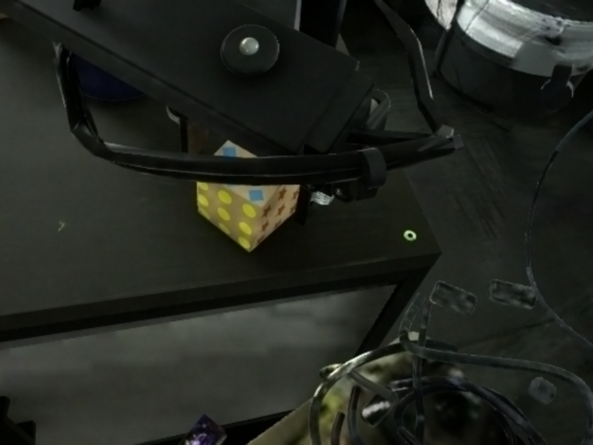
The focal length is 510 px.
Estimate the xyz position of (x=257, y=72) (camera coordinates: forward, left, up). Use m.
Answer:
(0.144, 0.011, 0.042)

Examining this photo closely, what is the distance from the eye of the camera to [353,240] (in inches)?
14.64

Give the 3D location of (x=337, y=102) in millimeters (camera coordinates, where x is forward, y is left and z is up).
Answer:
(145, -12, 34)

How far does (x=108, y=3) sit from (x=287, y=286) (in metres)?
0.238

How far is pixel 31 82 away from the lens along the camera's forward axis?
424mm

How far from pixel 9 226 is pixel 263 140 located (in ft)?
0.888

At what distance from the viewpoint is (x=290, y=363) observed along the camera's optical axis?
1.641 ft

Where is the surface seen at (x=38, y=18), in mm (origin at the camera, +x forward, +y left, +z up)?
(164, 83, 66)

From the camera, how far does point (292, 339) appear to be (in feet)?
1.472

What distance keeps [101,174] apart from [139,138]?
0.045 m

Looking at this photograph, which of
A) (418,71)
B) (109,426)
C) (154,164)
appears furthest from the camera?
(109,426)

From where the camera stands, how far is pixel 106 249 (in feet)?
1.118

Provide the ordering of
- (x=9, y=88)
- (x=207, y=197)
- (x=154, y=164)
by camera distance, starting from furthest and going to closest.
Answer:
(x=9, y=88) → (x=207, y=197) → (x=154, y=164)

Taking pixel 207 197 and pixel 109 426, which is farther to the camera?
pixel 109 426

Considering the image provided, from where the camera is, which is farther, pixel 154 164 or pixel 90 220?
pixel 90 220

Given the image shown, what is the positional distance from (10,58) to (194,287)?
27.8cm

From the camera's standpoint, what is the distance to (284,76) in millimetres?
148

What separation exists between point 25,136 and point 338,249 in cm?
25.4

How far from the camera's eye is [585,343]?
0.303 m

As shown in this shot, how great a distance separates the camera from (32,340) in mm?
341

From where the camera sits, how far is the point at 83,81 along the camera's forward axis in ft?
1.327

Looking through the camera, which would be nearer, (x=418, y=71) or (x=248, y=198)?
(x=418, y=71)

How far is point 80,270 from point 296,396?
0.356 meters
